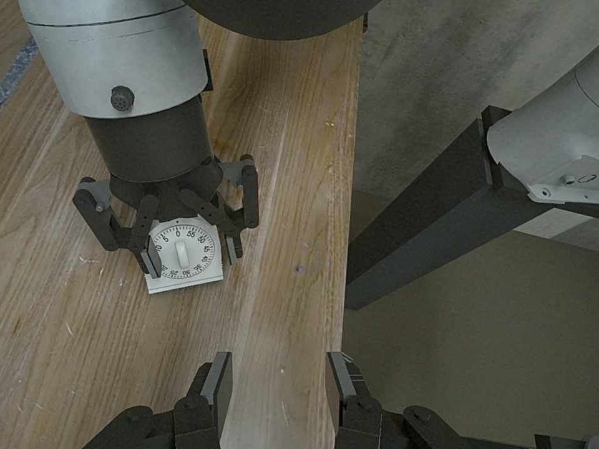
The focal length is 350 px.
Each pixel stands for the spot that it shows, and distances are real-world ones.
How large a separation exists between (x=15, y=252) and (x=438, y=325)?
140.4 cm

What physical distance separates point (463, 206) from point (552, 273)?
1371 millimetres

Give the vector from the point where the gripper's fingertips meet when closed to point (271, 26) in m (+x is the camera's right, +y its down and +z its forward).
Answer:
(0.001, -0.136, -0.053)

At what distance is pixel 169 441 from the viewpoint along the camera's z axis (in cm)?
11.8

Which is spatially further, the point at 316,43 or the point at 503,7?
the point at 503,7

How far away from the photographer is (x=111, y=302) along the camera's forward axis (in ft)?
1.187

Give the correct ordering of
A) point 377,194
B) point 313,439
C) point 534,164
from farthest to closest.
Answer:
point 377,194, point 534,164, point 313,439

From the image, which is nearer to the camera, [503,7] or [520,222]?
[520,222]

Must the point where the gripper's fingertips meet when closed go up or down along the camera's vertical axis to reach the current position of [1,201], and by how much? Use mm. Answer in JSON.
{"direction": "up", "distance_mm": 98}

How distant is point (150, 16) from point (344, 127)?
1.348 ft

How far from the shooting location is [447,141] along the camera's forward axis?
1283mm

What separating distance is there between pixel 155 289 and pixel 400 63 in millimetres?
970

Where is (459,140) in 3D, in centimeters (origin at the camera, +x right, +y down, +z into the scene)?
(29.8, -15.7, 67.9)

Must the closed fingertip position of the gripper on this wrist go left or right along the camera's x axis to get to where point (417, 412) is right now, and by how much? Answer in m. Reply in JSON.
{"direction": "right", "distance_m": 0.050}

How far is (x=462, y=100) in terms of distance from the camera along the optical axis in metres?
1.128

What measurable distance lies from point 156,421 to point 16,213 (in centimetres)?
37.3

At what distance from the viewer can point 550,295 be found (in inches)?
63.79

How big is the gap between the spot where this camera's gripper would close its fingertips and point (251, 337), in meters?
0.226

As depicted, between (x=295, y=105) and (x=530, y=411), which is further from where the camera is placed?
(x=530, y=411)

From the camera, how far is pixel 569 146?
504 millimetres

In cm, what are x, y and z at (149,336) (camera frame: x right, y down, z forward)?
(-15.6, 11.6, 35.8)

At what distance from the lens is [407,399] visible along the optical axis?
4.153 feet

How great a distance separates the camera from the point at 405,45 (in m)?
0.988

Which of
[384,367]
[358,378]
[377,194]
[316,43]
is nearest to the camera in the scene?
[358,378]

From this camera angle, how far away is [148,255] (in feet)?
0.979

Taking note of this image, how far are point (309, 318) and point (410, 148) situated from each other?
1.079m

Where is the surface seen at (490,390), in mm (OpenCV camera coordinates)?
(708, 619, 1360)
